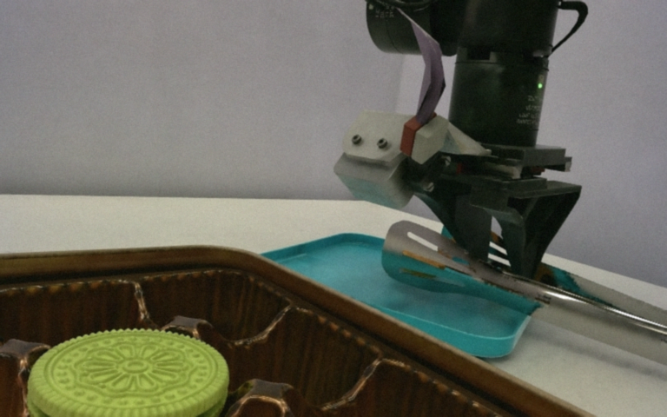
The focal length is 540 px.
Question: In this image, which is closer: the spot at 563,401 or the spot at 271,5? Answer in JSON.
Answer: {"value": "spot at 563,401"}

Question: Would the spot at 453,383 be farther from the viewpoint than the spot at 159,152? Answer in JSON.
Answer: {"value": false}

Question: Estimate, in the real 3D scene, the distance from the spot at 549,306 to the spot at 159,152. Answer in centimeters. Answer in JSON.
Answer: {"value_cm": 48.0}

Question: Which is more close to camera, the spot at 549,306 or the spot at 649,218? Answer in JSON.
Answer: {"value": "spot at 549,306"}

Question: From this vantage point, how far off is the spot at 89,387? Answer in centimeters. Answer in JSON.
Answer: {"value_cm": 11.6}

